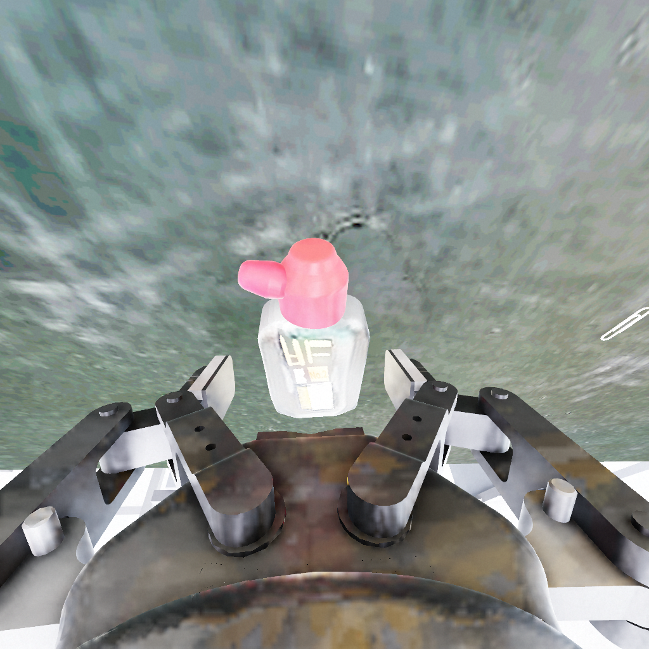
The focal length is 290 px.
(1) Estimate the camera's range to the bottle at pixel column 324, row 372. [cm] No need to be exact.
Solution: Around 14 cm.
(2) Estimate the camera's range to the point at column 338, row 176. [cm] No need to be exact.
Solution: Around 10 cm.
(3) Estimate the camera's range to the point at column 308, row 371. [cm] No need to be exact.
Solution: Around 14 cm.
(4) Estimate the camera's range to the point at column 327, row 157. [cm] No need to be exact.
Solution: Around 10 cm.
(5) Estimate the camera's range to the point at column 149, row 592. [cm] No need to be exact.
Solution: Around 5 cm.
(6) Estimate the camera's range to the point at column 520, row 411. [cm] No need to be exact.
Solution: Around 9 cm.
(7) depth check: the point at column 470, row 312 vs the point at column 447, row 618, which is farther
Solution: The point at column 470, row 312.
